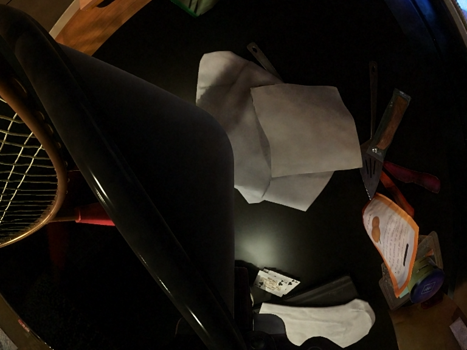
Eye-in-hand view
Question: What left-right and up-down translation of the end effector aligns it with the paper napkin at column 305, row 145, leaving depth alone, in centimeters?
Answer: 12.2cm to the right / 1.5cm up

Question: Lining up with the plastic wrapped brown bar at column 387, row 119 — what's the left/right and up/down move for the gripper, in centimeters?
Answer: 29.8cm to the right / 7.3cm up

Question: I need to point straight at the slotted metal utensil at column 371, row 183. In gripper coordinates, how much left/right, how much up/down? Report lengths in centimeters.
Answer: 26.7cm to the right / 5.1cm down

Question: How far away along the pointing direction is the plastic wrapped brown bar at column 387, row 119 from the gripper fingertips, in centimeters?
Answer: 28.4cm

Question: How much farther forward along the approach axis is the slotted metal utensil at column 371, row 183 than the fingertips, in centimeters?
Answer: 26.9cm

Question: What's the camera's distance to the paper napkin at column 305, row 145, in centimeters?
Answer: 35.8cm

